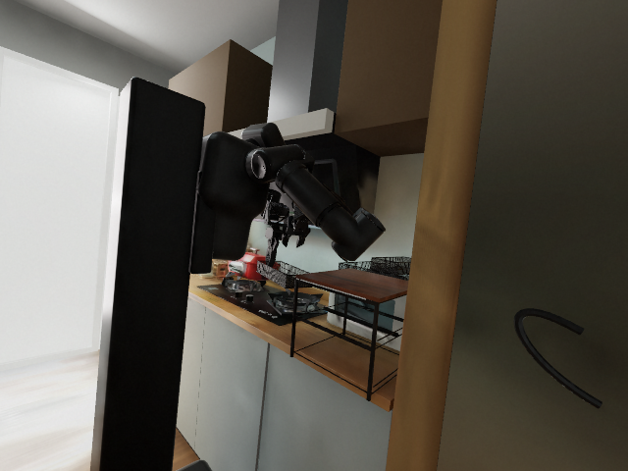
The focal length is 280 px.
### please estimate depth for the brown wooden board at (386, 287)
(Unit: centimetres)
Seen from the camera, the brown wooden board at (386, 287) lies at a depth of 82.6 cm.

### How far is the black mesh drawer at (283, 271) located from the brown wooden board at (386, 287) (centimetres)?
The brown wooden board at (386, 287) lies at a distance from the black mesh drawer at (283, 271) of about 56.2 cm.

### Estimate the real-world distance between the surface at (347, 308) and the black gas stove at (225, 293). (Unit: centimetres)
Going straight from the surface at (347, 308) to the black gas stove at (225, 293) covers 71.6 cm.

